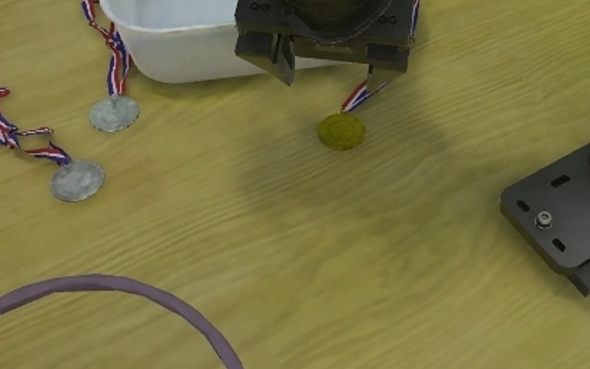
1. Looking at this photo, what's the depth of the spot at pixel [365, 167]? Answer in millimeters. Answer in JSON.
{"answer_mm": 544}
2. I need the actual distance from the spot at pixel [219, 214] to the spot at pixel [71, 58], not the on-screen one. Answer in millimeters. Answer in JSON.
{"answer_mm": 208}
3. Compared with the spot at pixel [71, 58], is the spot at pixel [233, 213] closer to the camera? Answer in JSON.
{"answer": true}
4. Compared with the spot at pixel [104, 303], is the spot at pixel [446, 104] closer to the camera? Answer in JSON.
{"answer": false}
